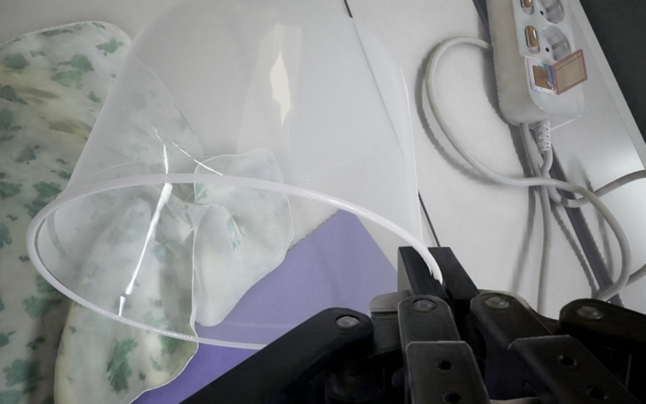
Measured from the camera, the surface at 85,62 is 13.7 inches away.
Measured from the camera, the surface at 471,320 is 5.0 inches away.
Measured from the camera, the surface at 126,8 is 14.6 inches away.
